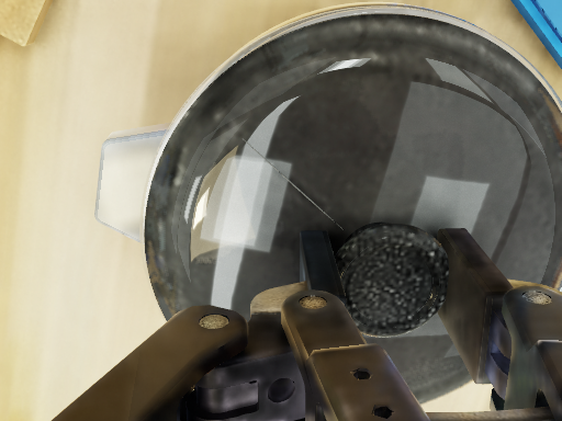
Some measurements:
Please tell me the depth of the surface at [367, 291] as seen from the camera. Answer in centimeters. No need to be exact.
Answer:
~16 centimeters.
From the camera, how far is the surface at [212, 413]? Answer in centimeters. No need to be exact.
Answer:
~12 centimeters.
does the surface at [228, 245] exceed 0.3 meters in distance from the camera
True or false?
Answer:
False.
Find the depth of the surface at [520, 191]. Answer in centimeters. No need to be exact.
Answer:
~17 centimeters.
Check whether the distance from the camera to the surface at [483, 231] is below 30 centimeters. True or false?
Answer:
True.
